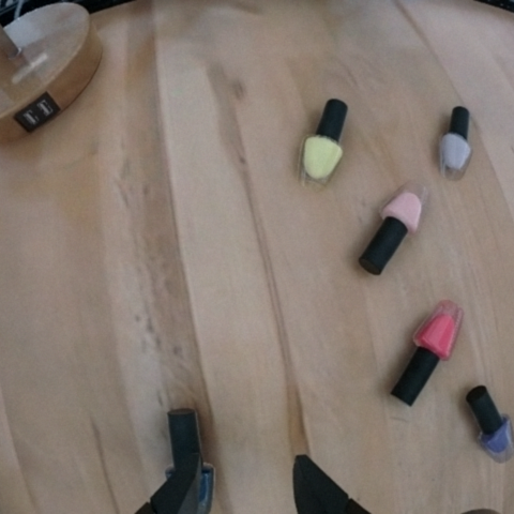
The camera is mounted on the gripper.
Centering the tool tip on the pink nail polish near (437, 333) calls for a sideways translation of 10.3cm right.
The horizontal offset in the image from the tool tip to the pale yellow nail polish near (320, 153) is 4.2cm right.
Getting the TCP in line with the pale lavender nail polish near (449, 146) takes 13.5cm right and 14.6cm up.
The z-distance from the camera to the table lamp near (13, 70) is 17.8cm.
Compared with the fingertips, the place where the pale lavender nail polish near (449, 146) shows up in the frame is higher.
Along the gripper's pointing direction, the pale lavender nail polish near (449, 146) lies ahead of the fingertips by 8.1cm.
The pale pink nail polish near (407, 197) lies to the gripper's right.
